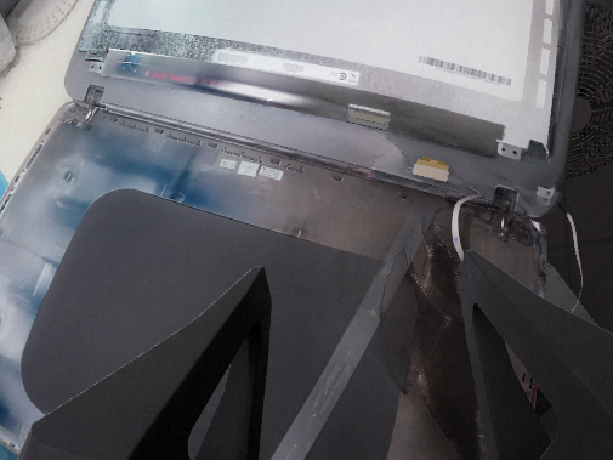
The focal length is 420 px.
Depth-wise, which is further back, the spot at pixel (517,401) or the spot at pixel (387,420)? the spot at pixel (387,420)
Along the viewing direction, how far away is the spot at pixel (273,131) in centimeters? around 26.6 cm
what depth is the spot at pixel (335,325) at
(Unit: centimeters) around 23.2 cm
Depth reading at the spot at pixel (477,449) in centimeters? around 19.9 cm
Checking: how far is the spot at pixel (440,414) from my camera right now in centimeters? around 20.9 cm
Less than 35 cm from the camera: is that where the spot at pixel (344,452) is? Reply YES or NO. YES
